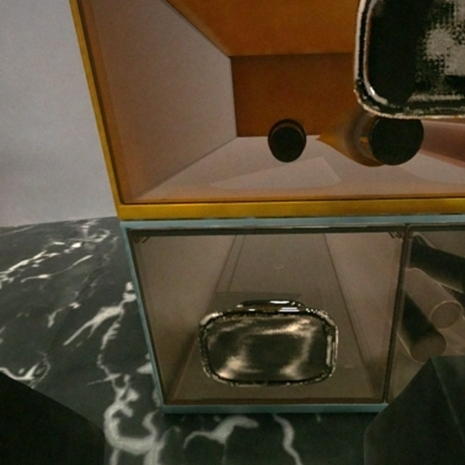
pixel (x=92, y=261) from gripper fingertips	22.6 cm
pixel (x=107, y=354) left-right relation to gripper	left
gripper translation to pixel (x=165, y=410)	3.4 cm left; 2.4 cm down; 4.5 cm forward
tool tip to pixel (x=107, y=354) along axis	7.9 cm
